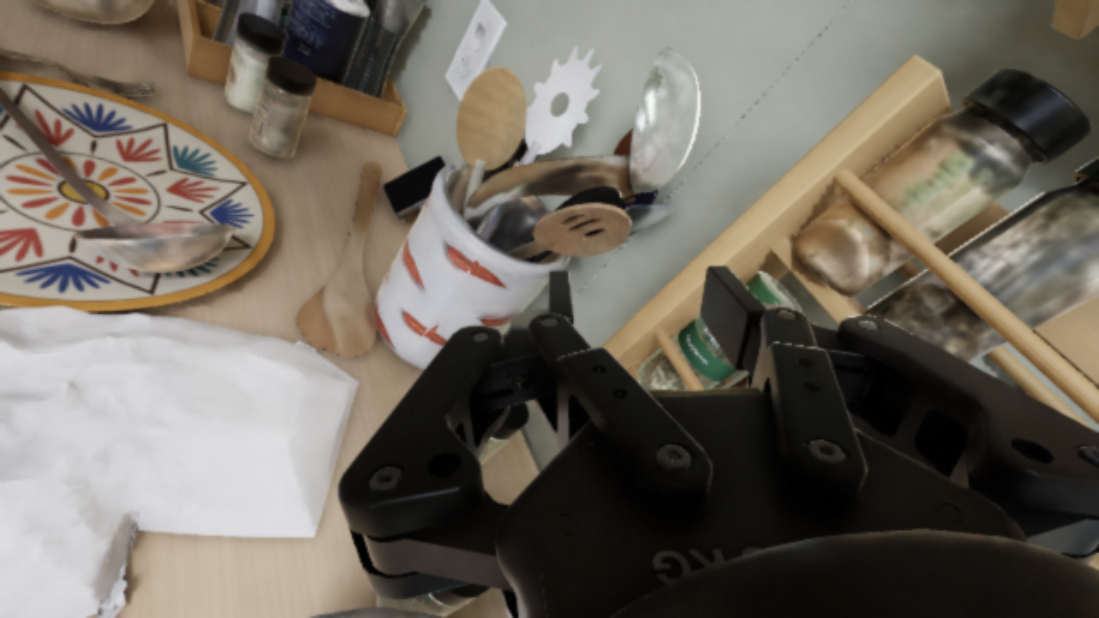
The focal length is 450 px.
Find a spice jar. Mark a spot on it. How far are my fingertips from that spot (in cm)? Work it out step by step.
Where the fingertips would meet: pixel (633, 288), depth: about 17.2 cm
Spice jar: pixel (979, 169), depth: about 18.9 cm
Forward = object depth - fingertip depth = 18.9 - 17.2 = 1.7 cm
Right of the fingertips: about 14.9 cm
Down from the fingertips: about -5.1 cm
Distance = sqrt(forward^2 + right^2 + down^2) = sqrt(1.7^2 + 14.9^2 + (-5.1)^2) = 15.8 cm
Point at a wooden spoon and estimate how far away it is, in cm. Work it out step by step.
Position in the image: (485, 150)
Opposite edges: (456, 141), (520, 141)
Apparent size = 520 - 456 = 64 px
Physical size: about 5.2 cm
Depth = focal length * physical size / apparent size = 450 * 5.2 / 64 = 36.6 cm
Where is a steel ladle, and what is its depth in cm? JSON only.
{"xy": [157, 241], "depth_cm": 31.4}
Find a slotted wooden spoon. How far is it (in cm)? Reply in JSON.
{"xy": [548, 236], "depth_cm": 34.3}
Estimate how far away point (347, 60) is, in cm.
62.3
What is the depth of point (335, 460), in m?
0.357
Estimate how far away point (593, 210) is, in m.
0.295
